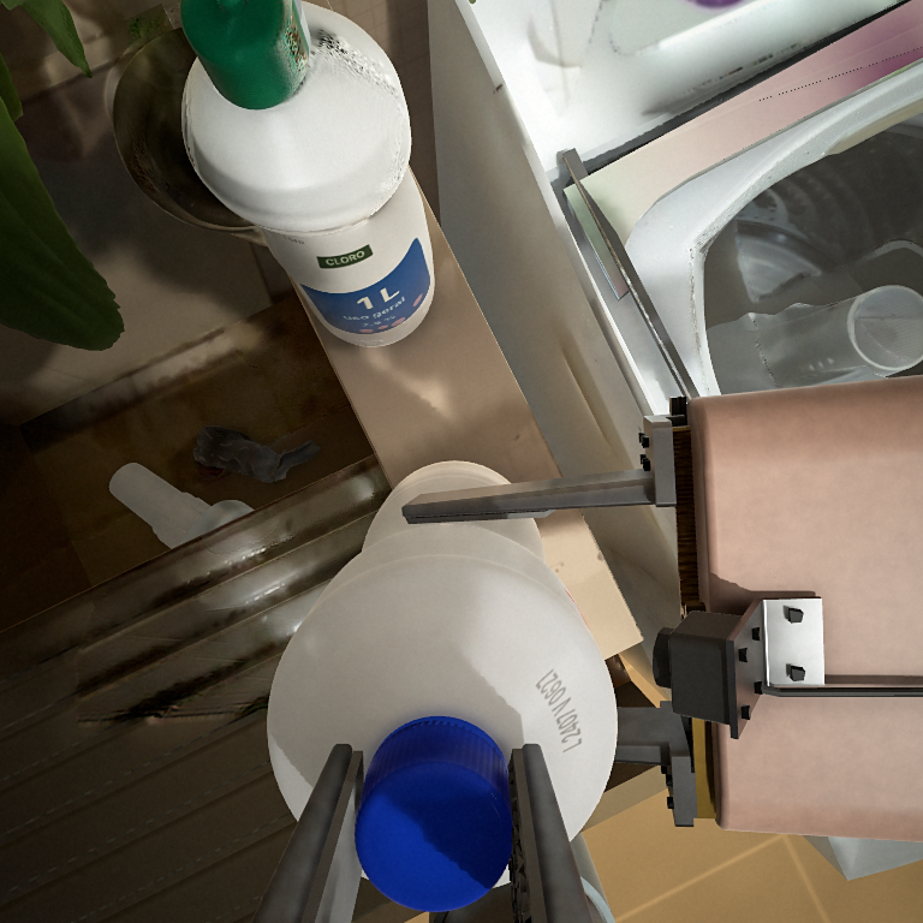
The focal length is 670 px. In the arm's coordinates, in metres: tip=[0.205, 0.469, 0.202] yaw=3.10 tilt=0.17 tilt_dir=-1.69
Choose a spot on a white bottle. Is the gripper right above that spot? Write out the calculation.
White bottle: at (339, 195)
Where the gripper would land: (450, 608)
Error right in the image ≈ -0.034 m
Error up in the image ≈ 0.161 m
Image right, in the arm's axes = (cos(yaw), sin(yaw)) = (cos(3.10), sin(3.10)) = (-0.999, 0.042)
Image up, in the arm's axes = (-sin(yaw), cos(yaw)) = (-0.042, -0.999)
Move = error right × image right + error up × image up = -0.034 × (-0.999, 0.042) + 0.161 × (-0.042, -0.999) = (0.027, -0.162) m
New position = tip + move = (0.205, 0.469) + (0.027, -0.162) = (0.232, 0.307) m
Length of the move = √(0.027² + (-0.162)²) = 0.164 m
Lined up (within 0.02 m)? 0.164 ≥ 0.02, so no
